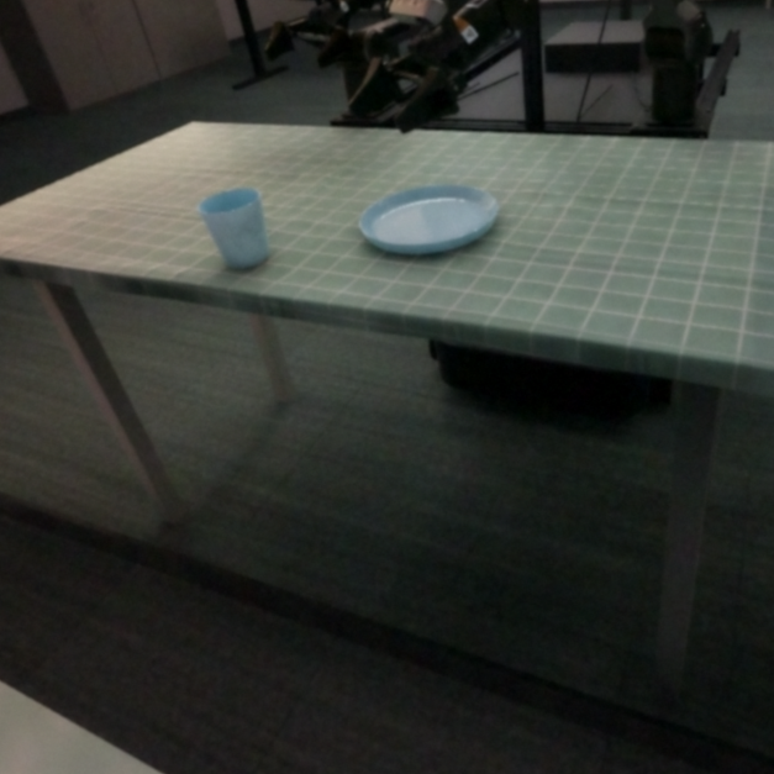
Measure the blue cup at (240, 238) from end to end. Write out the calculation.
Physical size ≈ 10.3 cm
Opposite edges: (225, 191), (250, 266)
Size in the image = √((250 - 225)² + (266 - 191)²) = 79 px
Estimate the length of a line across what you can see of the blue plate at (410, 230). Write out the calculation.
Physical size ≈ 18.0 cm
Opposite edges: (360, 219), (495, 219)
Size in the image = 495 - 360 = 135 px
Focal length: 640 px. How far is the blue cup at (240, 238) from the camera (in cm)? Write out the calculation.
Depth = focal length · physical size / size in the image = 640 · 10.3 / 79 = 83.4 cm
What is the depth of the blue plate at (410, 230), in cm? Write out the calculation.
Depth = focal length · physical size / size in the image = 640 · 18.0 / 135 = 85.3 cm
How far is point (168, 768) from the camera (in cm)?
102.0
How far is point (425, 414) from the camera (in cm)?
166.1
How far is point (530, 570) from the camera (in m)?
1.249
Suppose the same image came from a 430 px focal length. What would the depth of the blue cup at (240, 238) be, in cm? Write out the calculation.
Depth = focal length · physical size / size in the image = 430 · 10.3 / 79 = 56.1 cm
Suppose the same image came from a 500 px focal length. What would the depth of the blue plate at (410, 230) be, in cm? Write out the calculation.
Depth = focal length · physical size / size in the image = 500 · 18.0 / 135 = 66.7 cm
